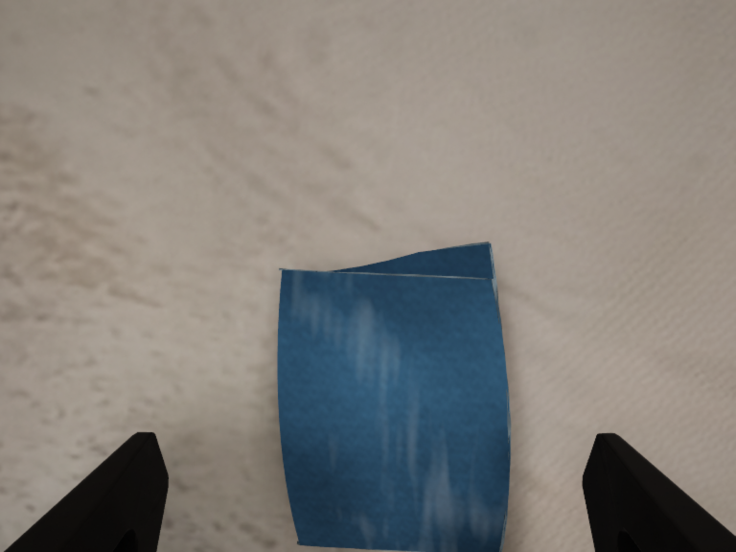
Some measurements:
Pixel (17, 398) has a depth from the camera of fifteen centimetres.
From the lens, the blue folded sheet @ (388, 450) is about fourteen centimetres away.
Pixel (517, 421) lies at roughly fifteen centimetres from the camera.
Pixel (597, 60) sits thirteen centimetres from the camera.
A straight line from pixel (201, 327) to the blue folded sheet @ (388, 450) would be five centimetres long.
By my estimate, pixel (393, 530) is fourteen centimetres from the camera.
